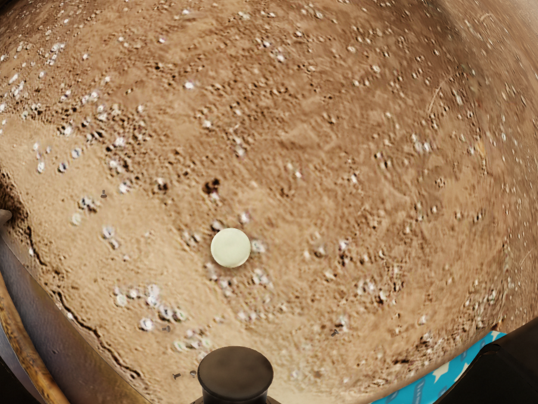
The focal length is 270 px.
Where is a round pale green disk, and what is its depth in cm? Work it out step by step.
Position in the image: (231, 255)
Opposite edges: (210, 247), (250, 247)
Size in the image = 250 − 210 = 40 px
Physical size ≈ 3.5 cm
Distance = focal length × physical size / size in the image = 270 × 3.5 / 40 = 23.6 cm
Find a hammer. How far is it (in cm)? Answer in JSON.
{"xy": [53, 397], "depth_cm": 17.4}
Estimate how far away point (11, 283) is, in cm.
20.6
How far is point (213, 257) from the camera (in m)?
0.229
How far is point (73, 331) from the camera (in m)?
0.207
